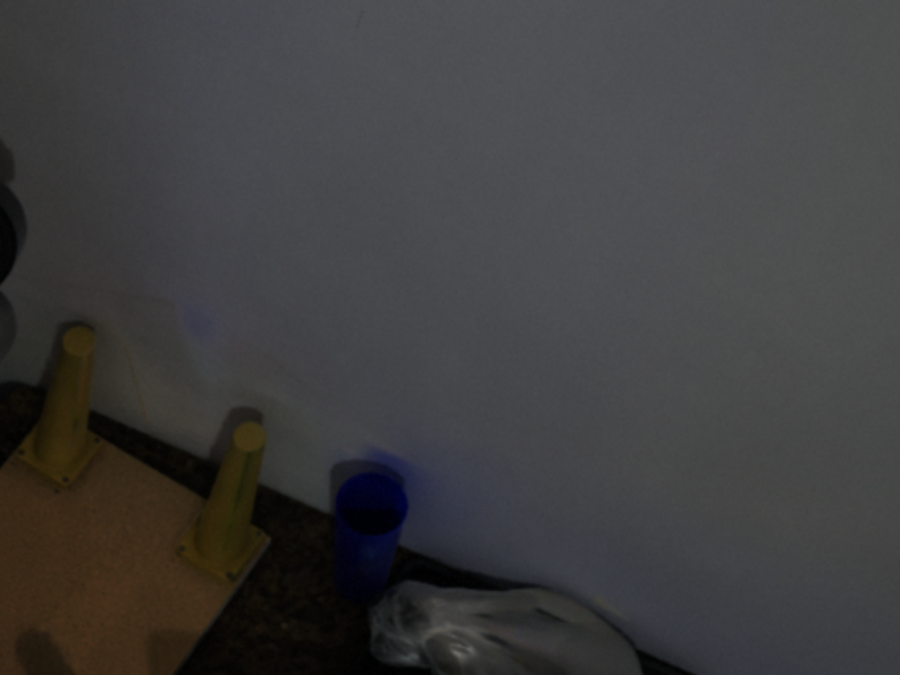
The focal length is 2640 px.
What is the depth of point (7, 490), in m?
2.442
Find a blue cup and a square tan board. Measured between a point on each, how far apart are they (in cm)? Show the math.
Blue cup: pixel (377, 523), depth ≈ 239.6 cm
Square tan board: pixel (40, 633), depth ≈ 237.8 cm
Gap in the image plane ≈ 32.0 cm
Depth gap = 239.6 - 237.8 = 1.8 cm
Straight-line distance = √(gap in the image plane² + depth gap²) = √(32.0² + 1.8²) = 32.1 cm
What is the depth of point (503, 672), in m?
2.355
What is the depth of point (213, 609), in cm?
240.5
